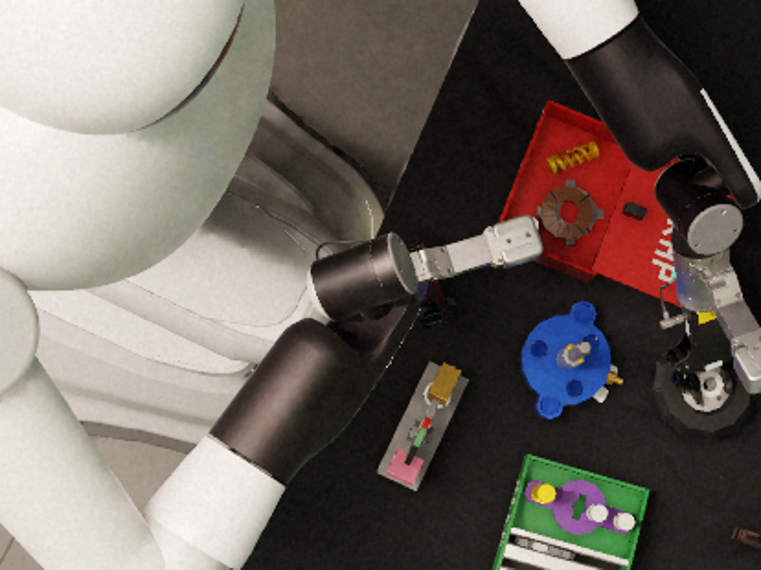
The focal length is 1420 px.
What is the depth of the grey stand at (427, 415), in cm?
153.2
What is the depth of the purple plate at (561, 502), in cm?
152.3
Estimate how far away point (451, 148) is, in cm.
159.2
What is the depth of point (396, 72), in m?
2.348
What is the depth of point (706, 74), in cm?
164.7
